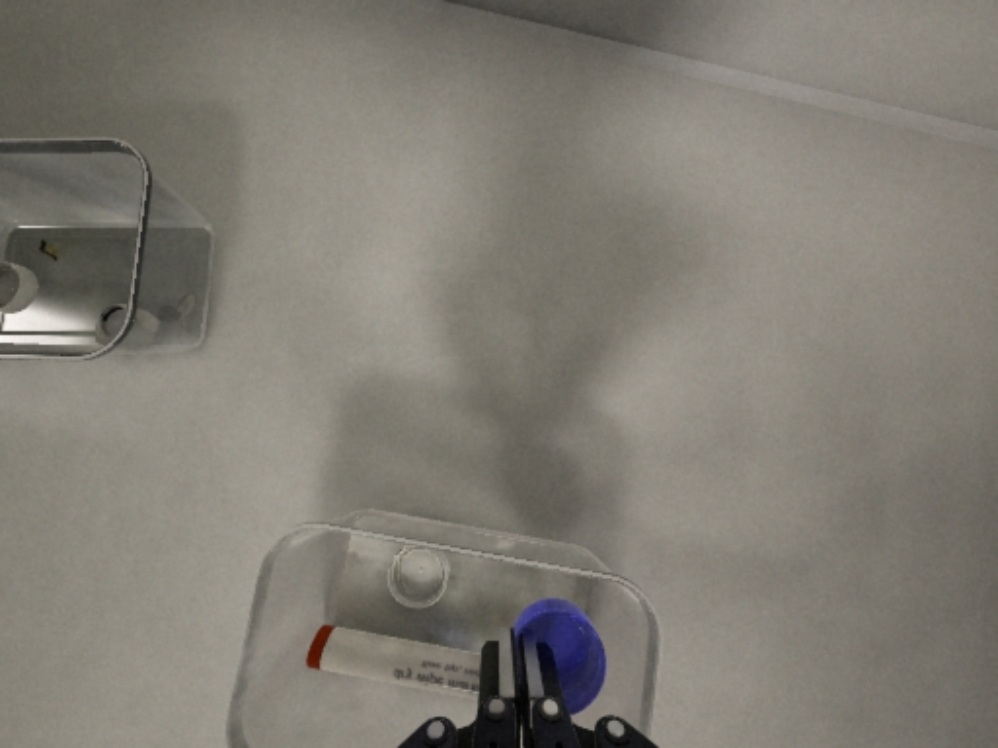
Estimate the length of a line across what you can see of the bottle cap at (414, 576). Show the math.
Real size: about 3.3 cm
Edge pixels: (387, 572), (445, 582)
Size in the image = sqrt((445 - 387)^2 + (582 - 572)^2) = 59 px
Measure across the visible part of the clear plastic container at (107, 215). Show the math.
Real size: about 10.8 cm
Edge pixels: (107, 138), (107, 354)
Size in the image = 354 - 138 = 216 px
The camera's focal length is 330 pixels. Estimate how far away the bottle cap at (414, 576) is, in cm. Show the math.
Depth = focal length * real size / size in the image = 330 * 3.3 / 59 = 18.5 cm
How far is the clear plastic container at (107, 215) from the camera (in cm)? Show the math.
Depth = focal length * real size / size in the image = 330 * 10.8 / 216 = 16.5 cm
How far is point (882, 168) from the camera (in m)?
0.207
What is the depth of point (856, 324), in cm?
19.8
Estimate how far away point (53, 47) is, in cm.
22.8
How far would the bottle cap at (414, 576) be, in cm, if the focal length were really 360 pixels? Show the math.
Depth = focal length * real size / size in the image = 360 * 3.3 / 59 = 20.1 cm
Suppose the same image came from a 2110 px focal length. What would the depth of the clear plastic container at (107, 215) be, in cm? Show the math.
Depth = focal length * real size / size in the image = 2110 * 10.8 / 216 = 105.5 cm
